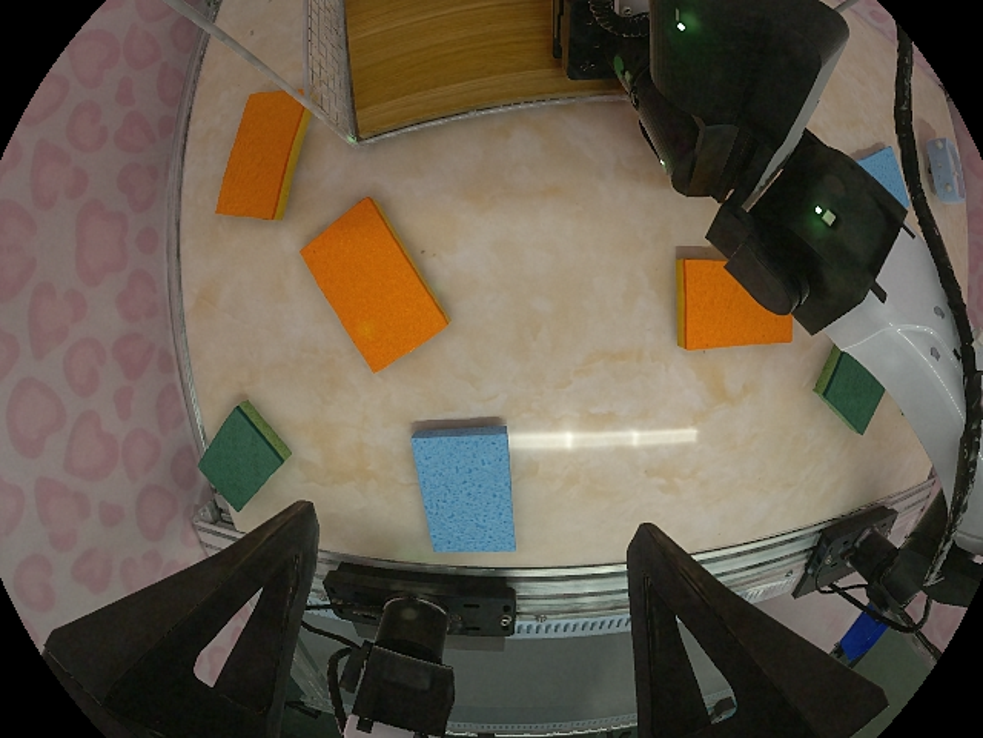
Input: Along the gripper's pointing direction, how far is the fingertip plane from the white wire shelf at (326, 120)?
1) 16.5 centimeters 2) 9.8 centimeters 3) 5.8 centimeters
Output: 1
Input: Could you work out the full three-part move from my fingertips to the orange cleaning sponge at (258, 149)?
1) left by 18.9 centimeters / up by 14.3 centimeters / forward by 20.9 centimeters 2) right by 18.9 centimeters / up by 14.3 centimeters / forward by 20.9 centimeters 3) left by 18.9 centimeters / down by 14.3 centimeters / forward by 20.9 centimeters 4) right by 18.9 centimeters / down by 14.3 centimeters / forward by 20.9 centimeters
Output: 1
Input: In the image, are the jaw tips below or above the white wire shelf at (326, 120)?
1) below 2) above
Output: 1
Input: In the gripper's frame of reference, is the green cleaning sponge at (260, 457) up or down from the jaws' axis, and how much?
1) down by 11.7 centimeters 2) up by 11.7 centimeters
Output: 1
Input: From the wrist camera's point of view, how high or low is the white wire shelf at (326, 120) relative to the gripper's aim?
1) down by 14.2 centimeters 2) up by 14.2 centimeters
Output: 2
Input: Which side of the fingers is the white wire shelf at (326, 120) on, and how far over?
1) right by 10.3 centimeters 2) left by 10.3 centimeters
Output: 2
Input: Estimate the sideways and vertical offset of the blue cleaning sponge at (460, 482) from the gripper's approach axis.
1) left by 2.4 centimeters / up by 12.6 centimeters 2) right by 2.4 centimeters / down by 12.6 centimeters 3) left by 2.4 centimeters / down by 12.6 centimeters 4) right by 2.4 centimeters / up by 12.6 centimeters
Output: 3
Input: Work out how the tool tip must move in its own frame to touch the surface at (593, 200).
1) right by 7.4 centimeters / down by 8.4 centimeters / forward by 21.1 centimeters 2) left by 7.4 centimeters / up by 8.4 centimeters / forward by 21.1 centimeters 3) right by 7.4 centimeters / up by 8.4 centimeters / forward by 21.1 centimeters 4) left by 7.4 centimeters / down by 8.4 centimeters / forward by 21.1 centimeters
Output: 3
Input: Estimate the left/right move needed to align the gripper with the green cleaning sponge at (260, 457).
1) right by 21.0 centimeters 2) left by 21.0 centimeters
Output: 2
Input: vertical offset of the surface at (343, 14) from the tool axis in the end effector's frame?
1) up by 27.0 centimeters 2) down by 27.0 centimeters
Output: 1
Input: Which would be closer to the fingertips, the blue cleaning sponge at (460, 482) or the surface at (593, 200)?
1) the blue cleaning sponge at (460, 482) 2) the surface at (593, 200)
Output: 1
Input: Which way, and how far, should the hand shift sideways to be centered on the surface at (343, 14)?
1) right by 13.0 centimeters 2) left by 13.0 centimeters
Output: 2
